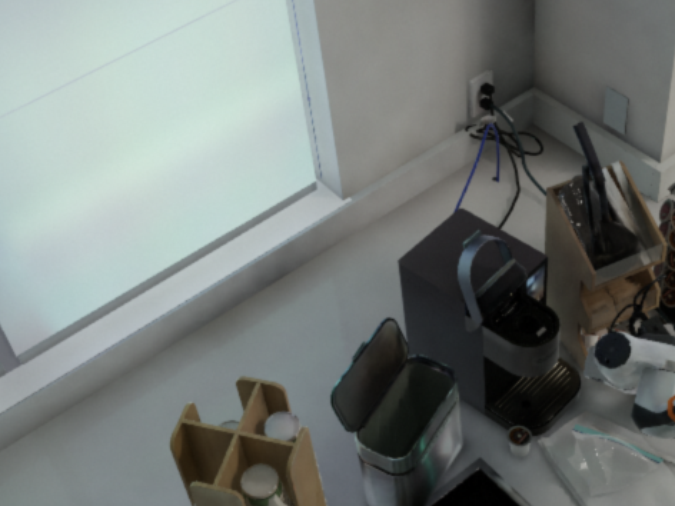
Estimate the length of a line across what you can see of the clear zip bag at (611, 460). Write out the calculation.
Actual span ≈ 11.7 cm
Edge pixels: (601, 493), (619, 439)
Span in pixels = √((619 − 601)² + (493 − 439)²) = 57 px
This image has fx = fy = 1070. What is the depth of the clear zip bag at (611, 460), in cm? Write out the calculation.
Distance = focal length × actual span / span in pixels = 1070 × 11.7 / 57 = 219.6 cm
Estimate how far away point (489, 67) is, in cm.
271.2
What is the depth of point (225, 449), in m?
1.799
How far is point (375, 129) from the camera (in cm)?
257.7
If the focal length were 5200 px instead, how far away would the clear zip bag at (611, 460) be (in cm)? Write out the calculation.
Distance = focal length × actual span / span in pixels = 5200 × 11.7 / 57 = 1067.4 cm
